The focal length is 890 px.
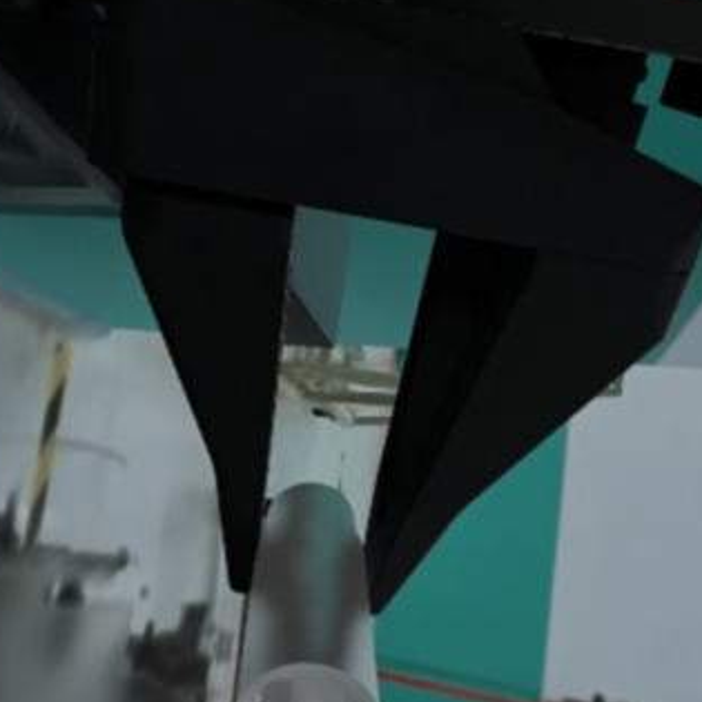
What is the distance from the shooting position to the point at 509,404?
0.380 feet

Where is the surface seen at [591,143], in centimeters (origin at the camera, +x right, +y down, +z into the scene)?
(2.6, -2.2, 10.2)

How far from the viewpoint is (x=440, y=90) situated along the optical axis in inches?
3.92

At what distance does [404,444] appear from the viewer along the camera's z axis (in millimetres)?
156

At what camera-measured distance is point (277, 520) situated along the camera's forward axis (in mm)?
161

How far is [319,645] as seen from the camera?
11.9cm

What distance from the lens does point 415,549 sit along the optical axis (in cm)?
13.8

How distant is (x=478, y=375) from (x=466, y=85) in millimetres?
34

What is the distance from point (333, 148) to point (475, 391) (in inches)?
1.41

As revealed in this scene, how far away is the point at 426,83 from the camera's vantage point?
9.9 cm

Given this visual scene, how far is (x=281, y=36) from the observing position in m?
0.10

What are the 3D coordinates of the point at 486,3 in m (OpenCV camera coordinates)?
(0.013, -0.035, 0.095)
